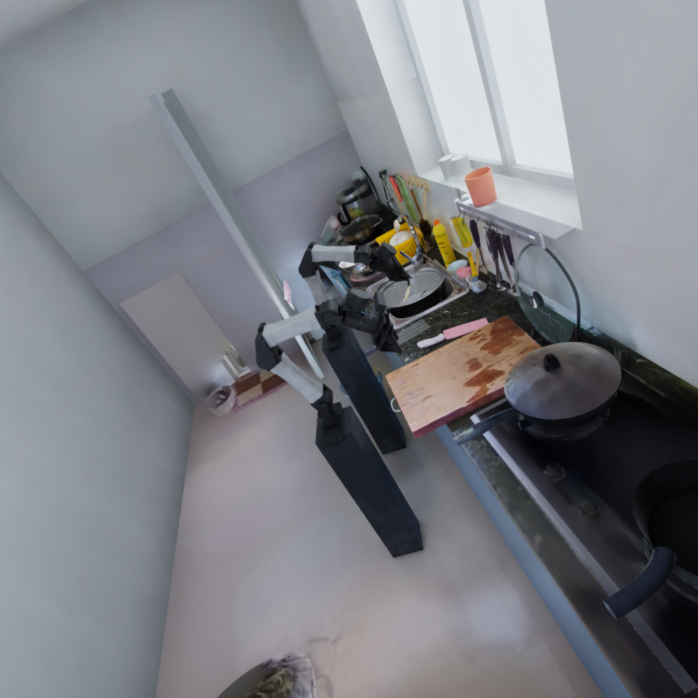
the pan near (677, 484) depth value = 0.91 m.
pixel (334, 409) camera range = 1.68 m.
camera depth of pixel (208, 102) = 2.92 m.
distant one of the wooden cutting board near (429, 380), the glass pot lid near (547, 298) = The wooden cutting board.
camera-to-pixel (679, 461) distance = 0.89 m.
